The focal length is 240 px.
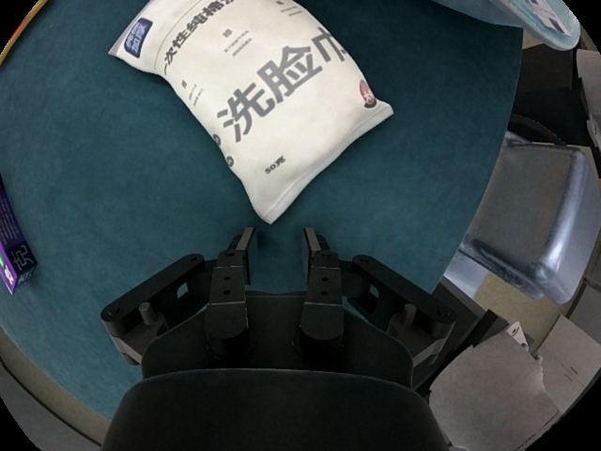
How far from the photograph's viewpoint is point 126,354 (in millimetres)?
64

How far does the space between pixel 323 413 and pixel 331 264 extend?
87 millimetres

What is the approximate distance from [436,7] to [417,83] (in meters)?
0.090

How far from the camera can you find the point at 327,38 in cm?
9.9

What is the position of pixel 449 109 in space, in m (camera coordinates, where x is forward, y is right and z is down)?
(0.145, 0.116, -0.090)

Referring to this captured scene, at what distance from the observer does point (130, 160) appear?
14.1 cm

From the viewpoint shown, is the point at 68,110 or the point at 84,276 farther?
the point at 84,276

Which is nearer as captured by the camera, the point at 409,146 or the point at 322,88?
the point at 322,88

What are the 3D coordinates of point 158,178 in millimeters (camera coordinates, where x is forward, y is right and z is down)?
(147, -101, -33)

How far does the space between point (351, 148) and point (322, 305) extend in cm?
11.5

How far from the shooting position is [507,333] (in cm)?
19.3

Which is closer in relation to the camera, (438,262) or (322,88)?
(322,88)

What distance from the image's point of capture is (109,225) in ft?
0.500

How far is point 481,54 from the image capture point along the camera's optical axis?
13.0 cm

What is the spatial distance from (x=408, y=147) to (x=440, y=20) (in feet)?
0.419

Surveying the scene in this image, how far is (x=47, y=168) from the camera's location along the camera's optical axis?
131mm

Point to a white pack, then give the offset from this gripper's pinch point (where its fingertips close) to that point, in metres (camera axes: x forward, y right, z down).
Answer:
(315, 109), offset (-0.044, 0.021, -0.071)

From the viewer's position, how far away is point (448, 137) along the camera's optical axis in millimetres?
151
